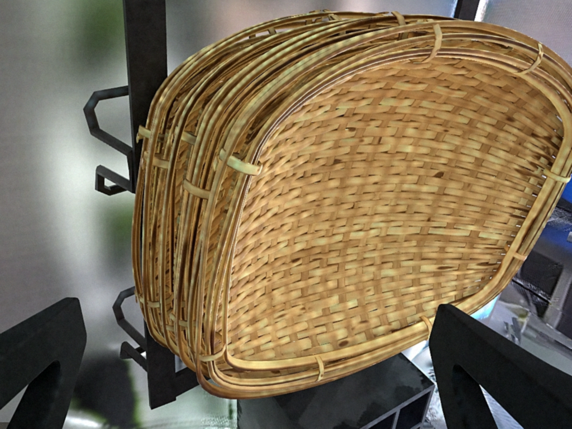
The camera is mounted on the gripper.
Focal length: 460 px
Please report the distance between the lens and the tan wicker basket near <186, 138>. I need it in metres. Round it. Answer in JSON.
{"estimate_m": 0.13}

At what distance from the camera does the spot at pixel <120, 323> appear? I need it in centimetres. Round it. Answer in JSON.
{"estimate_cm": 24}

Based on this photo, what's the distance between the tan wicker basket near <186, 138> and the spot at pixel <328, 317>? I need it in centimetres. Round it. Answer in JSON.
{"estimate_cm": 12}

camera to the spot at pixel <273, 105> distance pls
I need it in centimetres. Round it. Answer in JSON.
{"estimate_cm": 12}

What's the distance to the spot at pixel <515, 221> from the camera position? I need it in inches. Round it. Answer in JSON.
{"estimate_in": 9}

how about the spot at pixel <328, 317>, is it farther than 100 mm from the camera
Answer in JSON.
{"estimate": true}

